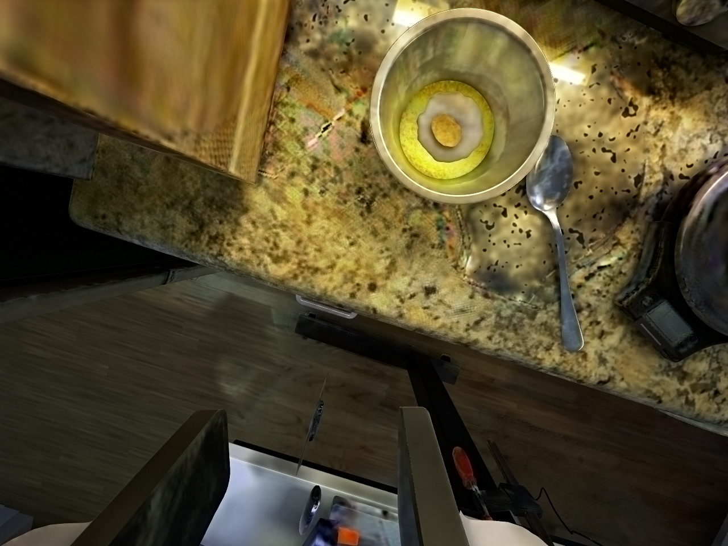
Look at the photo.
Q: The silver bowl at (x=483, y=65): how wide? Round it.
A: About 6 inches.
